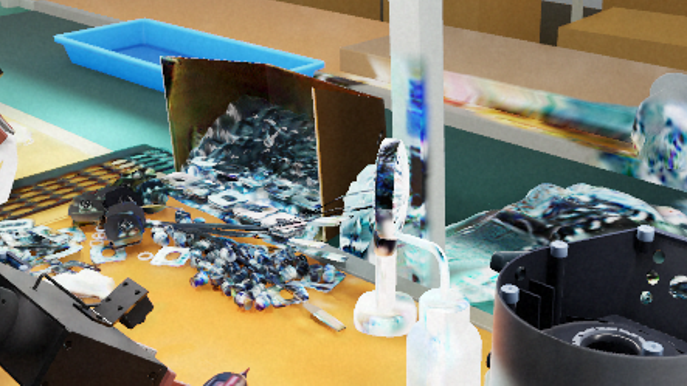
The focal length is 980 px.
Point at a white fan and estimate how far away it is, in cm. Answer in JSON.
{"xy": [374, 312], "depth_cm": 102.1}
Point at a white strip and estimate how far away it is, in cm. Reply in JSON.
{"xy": [5, 155], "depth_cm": 137.2}
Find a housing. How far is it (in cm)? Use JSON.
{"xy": [565, 310], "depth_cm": 54.1}
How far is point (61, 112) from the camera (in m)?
1.844
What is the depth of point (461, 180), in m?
1.481
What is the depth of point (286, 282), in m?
1.123
